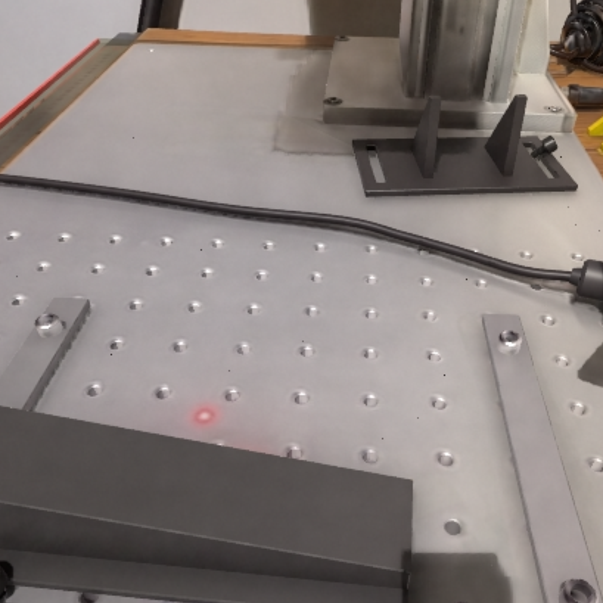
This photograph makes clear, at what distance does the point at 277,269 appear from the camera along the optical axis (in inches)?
11.05

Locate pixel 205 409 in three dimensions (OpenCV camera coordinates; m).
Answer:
(-0.034, 0.038, 0.212)

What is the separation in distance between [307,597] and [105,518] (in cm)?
5.6

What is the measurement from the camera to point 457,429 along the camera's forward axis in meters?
0.20

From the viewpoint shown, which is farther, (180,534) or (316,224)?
(316,224)

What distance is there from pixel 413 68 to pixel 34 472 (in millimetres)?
353

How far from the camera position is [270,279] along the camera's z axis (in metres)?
0.27

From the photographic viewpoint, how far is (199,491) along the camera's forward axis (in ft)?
0.52

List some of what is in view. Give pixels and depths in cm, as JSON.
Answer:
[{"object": "silver metal strip", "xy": [538, 456], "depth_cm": 18.3}, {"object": "black angle bracket", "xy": [151, 488], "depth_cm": 15.8}, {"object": "black finned fixture plate", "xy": [440, 159], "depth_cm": 36.0}]

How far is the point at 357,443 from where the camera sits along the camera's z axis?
0.20m

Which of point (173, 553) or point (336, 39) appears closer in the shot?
point (173, 553)

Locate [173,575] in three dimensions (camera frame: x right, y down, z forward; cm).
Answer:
(-3.5, 7.4, 15.8)

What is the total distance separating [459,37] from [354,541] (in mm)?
347

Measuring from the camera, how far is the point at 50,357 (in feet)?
0.75

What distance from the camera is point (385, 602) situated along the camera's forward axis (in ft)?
0.49

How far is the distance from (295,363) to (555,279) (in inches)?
4.79

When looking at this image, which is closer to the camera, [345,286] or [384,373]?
[384,373]

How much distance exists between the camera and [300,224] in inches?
12.29
